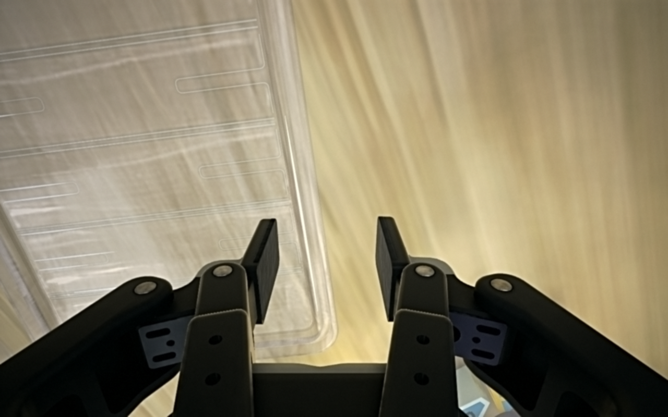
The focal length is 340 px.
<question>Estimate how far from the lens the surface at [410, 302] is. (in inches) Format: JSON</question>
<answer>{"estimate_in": 3.2}</answer>
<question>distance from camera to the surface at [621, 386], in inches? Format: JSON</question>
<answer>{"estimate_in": 2.3}</answer>
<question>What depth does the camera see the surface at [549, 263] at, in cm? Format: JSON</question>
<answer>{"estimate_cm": 25.4}</answer>
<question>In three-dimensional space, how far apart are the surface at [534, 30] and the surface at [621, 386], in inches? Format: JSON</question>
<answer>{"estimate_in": 7.9}</answer>
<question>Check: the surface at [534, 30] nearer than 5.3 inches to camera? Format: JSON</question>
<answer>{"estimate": false}</answer>
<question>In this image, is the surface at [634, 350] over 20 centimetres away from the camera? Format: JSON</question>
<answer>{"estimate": true}</answer>
